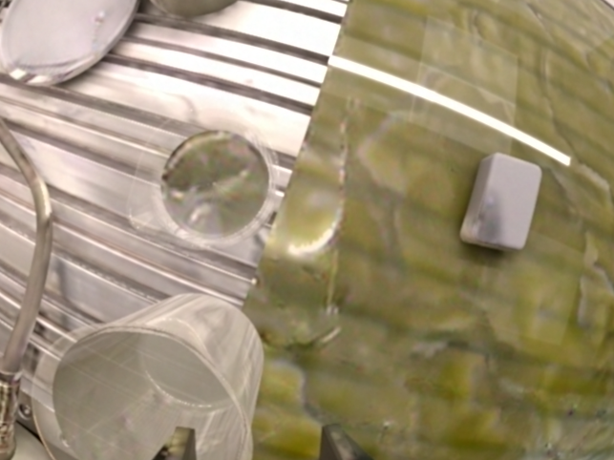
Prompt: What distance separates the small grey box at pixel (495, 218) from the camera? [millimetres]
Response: approximately 229 mm

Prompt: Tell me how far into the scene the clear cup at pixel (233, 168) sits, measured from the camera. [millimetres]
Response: approximately 184 mm

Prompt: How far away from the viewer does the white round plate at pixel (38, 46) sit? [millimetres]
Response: approximately 220 mm

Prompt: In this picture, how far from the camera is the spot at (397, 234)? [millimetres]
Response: approximately 247 mm

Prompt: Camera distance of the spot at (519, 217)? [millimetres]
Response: approximately 230 mm

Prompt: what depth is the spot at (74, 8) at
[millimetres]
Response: approximately 224 mm

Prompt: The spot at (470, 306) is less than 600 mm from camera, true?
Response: yes

